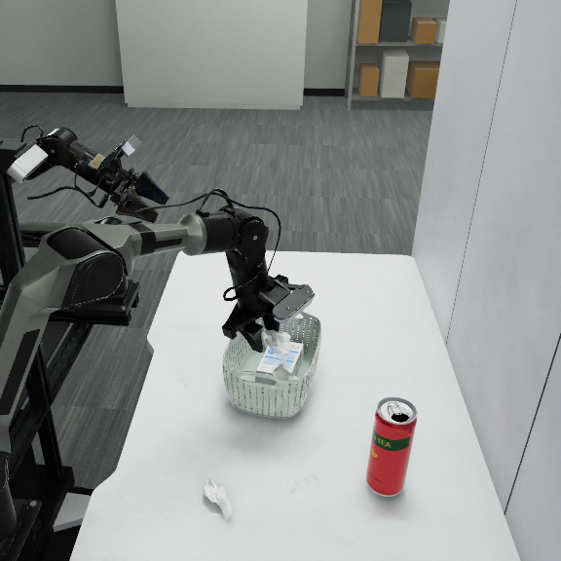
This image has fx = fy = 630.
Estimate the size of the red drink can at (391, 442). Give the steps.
Physical size ~ 15.1 cm
Edges: (383, 496), (399, 397)
Apparent size = sqrt((399 - 383)**2 + (496 - 397)**2) = 100 px
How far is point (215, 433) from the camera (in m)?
1.047
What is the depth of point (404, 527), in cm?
88.1
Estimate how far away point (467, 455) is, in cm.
99.6
